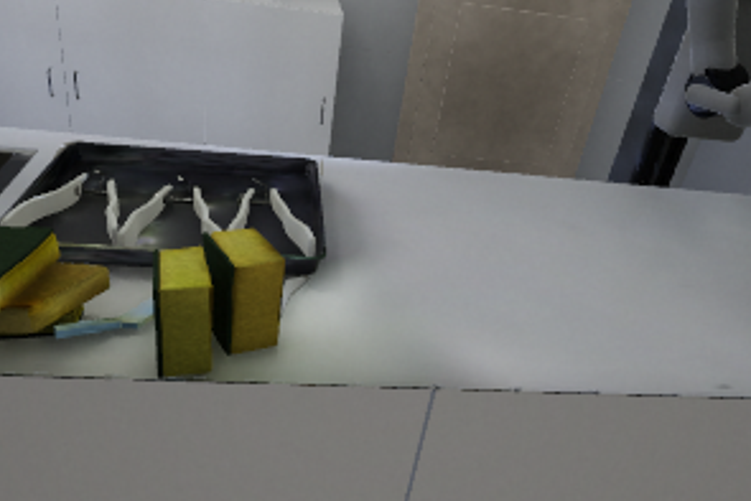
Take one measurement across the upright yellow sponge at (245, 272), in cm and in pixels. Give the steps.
True span ≈ 11.5 cm
Edge pixels: (241, 228), (253, 350)
Apparent span = √((253 − 241)² + (350 − 228)²) = 123 px
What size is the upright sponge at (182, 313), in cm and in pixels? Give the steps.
True span ≈ 11.2 cm
Edge pixels: (182, 249), (182, 375)
Apparent span = 375 − 249 = 126 px
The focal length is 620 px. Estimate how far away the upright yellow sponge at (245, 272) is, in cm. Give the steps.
Distance from the camera = focal length × true span ÷ apparent span = 620 × 11.5 ÷ 123 = 58.0 cm
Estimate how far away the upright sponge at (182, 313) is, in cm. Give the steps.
Distance from the camera = focal length × true span ÷ apparent span = 620 × 11.2 ÷ 126 = 55.1 cm
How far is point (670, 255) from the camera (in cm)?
90.8
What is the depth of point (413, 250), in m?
0.81
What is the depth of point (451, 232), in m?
0.87
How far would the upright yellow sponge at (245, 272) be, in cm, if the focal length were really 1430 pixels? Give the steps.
Distance from the camera = focal length × true span ÷ apparent span = 1430 × 11.5 ÷ 123 = 133.7 cm
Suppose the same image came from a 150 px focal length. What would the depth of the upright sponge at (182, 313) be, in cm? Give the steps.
Distance from the camera = focal length × true span ÷ apparent span = 150 × 11.2 ÷ 126 = 13.3 cm
